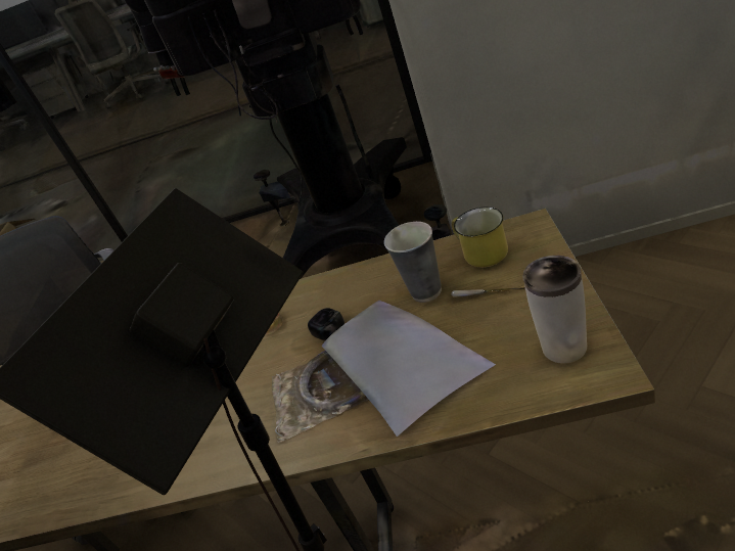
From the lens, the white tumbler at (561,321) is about 0.88 meters away.
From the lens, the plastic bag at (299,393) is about 1.06 meters away.
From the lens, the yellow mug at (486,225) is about 1.22 meters away.
